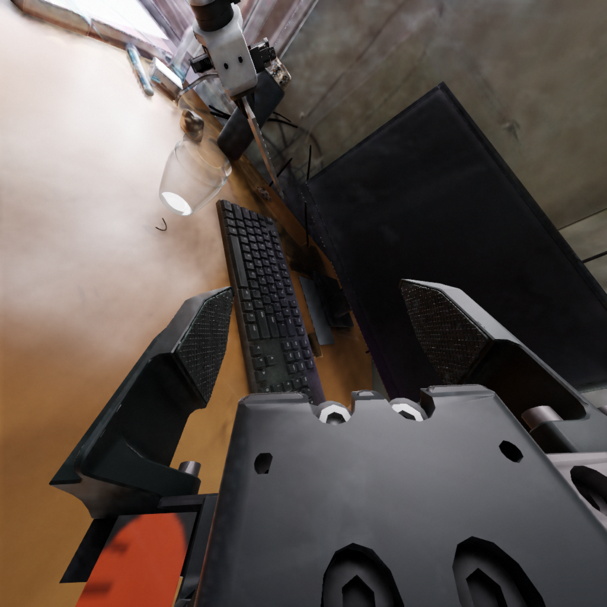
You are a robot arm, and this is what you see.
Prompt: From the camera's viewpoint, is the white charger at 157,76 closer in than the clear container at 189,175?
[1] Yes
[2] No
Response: [2]

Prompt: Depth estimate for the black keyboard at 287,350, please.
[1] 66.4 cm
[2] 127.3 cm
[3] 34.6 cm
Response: [3]

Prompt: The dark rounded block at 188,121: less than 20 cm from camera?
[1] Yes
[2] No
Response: [2]

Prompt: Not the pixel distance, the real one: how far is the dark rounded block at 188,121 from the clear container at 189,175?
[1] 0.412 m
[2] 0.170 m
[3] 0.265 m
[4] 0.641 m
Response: [3]

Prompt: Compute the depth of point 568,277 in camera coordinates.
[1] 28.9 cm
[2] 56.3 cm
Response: [1]

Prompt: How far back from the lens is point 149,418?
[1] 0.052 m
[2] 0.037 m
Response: [1]

